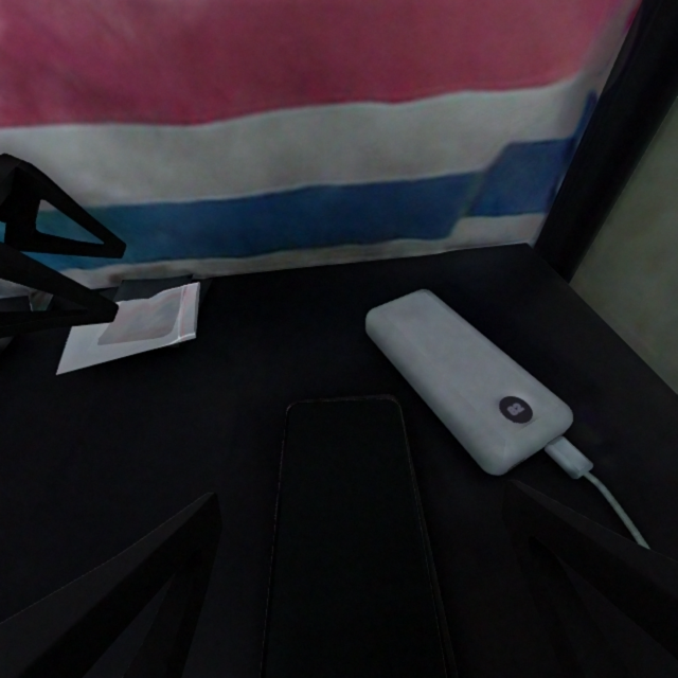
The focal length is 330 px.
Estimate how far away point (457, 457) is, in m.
0.21
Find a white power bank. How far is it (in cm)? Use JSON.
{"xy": [494, 433], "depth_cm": 19.2}
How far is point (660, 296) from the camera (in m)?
0.31
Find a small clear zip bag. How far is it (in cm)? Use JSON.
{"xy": [126, 337], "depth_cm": 28.2}
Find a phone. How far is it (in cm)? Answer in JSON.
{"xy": [366, 624], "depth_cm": 14.3}
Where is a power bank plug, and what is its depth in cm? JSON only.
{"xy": [564, 447], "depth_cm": 19.7}
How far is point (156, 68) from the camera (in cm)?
19.8
